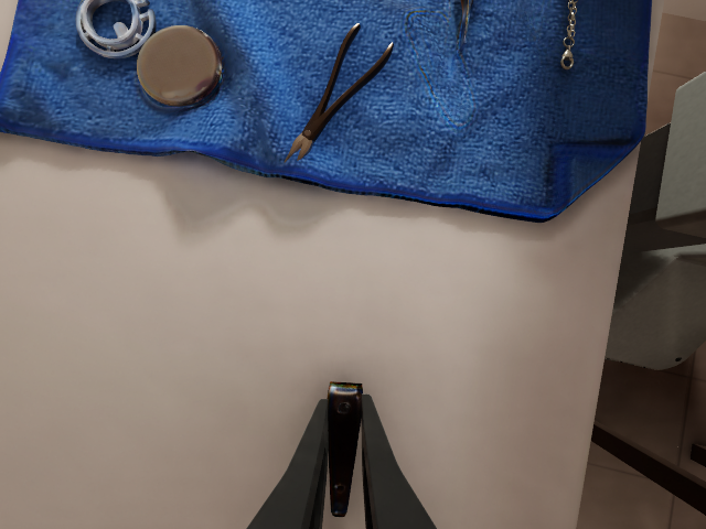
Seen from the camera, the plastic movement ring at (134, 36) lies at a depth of 14.6 centimetres.
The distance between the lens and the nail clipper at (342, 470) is 11.3 centimetres.
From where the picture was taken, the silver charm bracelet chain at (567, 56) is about 14.3 centimetres away.
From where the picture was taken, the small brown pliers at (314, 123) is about 13.8 centimetres away.
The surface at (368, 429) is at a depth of 9.0 centimetres.
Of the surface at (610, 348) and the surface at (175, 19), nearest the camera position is the surface at (175, 19).
